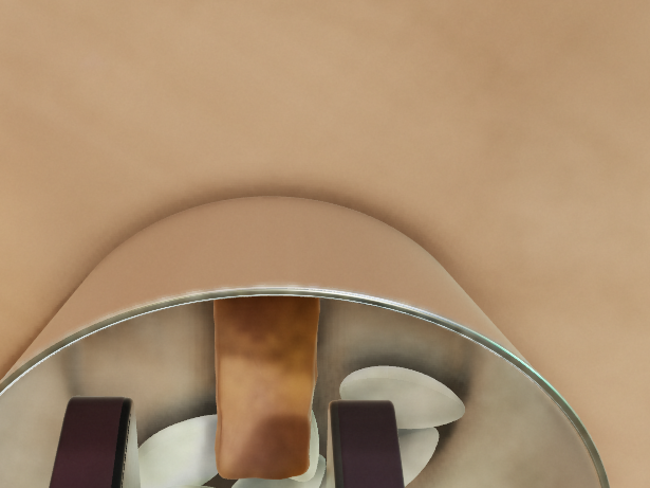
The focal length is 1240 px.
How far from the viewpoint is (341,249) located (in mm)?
126

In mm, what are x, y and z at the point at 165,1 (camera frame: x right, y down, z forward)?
(-17, -26, 131)

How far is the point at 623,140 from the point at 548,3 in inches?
0.77

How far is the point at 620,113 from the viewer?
0.141 metres

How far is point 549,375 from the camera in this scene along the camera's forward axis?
0.162 meters

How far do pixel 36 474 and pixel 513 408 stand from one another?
58mm

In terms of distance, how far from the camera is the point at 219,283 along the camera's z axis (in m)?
0.114

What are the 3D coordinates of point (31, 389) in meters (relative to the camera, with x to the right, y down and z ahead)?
(-0.034, 0.017, 0.144)

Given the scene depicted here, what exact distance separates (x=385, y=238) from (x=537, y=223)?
2.3 cm

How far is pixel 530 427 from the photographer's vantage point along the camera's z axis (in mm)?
143

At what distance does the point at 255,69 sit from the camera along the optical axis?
0.136 meters

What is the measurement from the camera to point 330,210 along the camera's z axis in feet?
0.459

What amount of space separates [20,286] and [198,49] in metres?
0.039

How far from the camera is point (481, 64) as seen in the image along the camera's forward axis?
137 mm

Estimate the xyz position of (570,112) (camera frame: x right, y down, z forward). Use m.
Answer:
(0.027, -0.015, 0.141)

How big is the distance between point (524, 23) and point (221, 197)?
0.039 m

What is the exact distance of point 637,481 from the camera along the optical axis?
0.173 m

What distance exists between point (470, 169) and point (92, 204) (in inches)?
1.73
